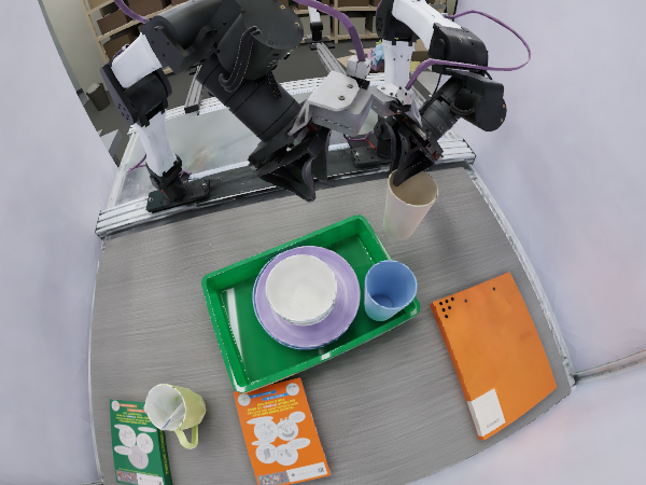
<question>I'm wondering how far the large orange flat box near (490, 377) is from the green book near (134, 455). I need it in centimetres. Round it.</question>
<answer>74 cm.</answer>
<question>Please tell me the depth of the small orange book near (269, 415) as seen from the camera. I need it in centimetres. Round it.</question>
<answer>44 cm.</answer>
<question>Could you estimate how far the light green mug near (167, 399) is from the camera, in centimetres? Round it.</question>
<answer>42 cm.</answer>
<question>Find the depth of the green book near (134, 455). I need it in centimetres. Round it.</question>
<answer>37 cm.</answer>
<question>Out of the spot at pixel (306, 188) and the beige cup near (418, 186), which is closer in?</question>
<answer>The spot at pixel (306, 188).</answer>
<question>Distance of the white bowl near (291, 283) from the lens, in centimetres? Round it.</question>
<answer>52 cm.</answer>
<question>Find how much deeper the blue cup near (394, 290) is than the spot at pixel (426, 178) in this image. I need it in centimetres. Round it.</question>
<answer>7 cm.</answer>
